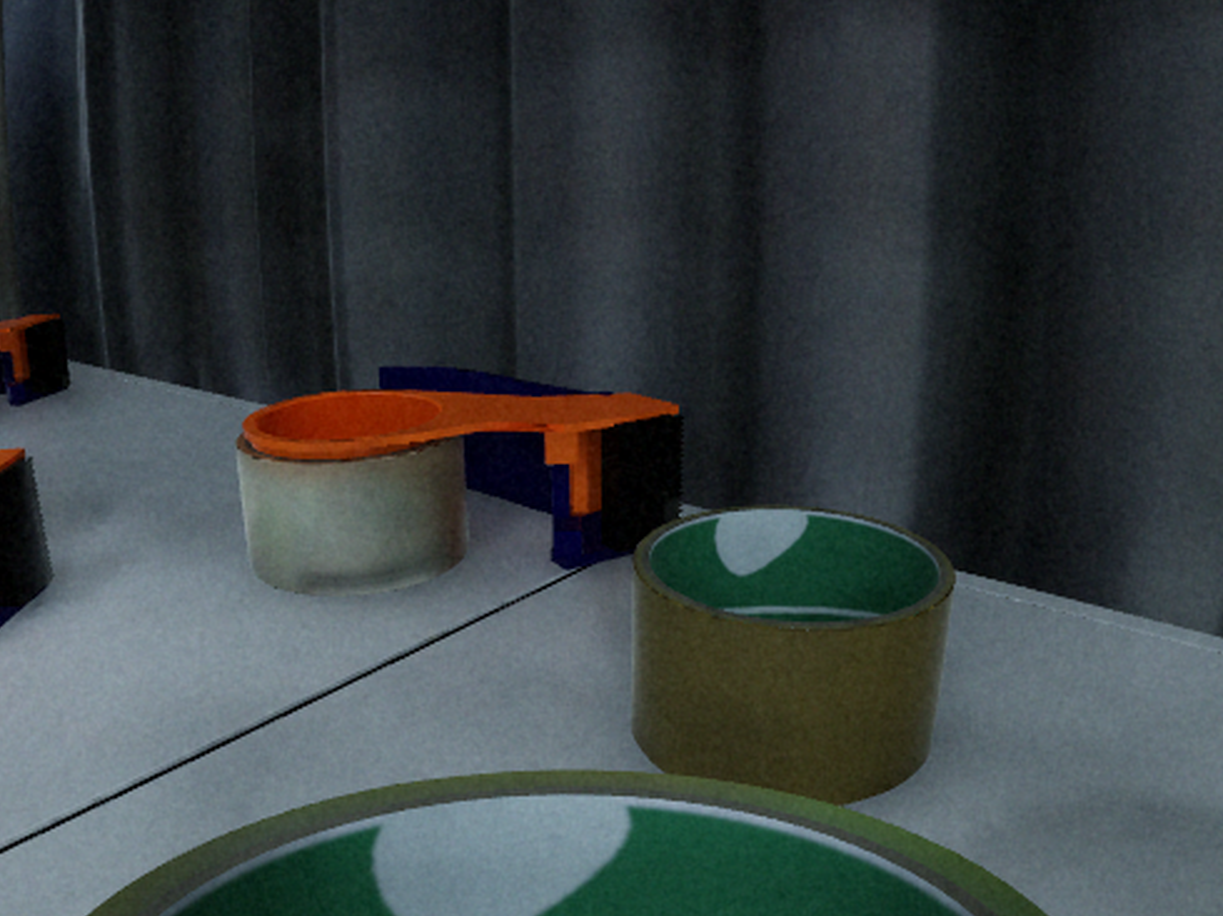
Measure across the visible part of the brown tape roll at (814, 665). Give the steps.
True size ≈ 8.0 cm
Opposite edges: (632, 628), (943, 673)
Size in pixels = √((943 - 632)² + (673 - 628)²) = 314 px
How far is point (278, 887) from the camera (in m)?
0.101
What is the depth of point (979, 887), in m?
0.092
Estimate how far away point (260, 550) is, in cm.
38.4
